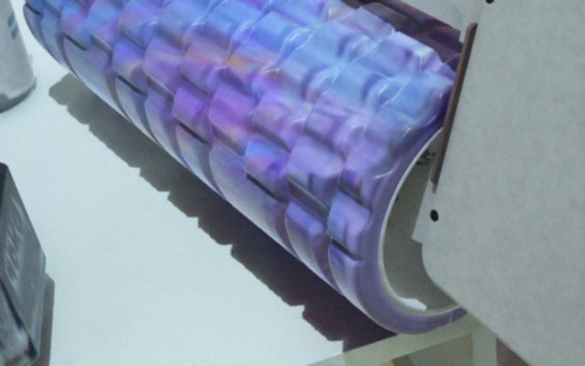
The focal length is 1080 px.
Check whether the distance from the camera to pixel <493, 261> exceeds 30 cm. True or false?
True
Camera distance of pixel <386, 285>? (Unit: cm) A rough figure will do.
Approx. 46 cm
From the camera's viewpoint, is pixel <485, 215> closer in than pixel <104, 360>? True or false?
True
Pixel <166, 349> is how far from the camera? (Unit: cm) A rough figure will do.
Approx. 53 cm
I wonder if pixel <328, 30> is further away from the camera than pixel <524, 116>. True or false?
True
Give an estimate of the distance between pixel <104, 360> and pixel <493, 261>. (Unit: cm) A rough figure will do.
Approx. 21 cm
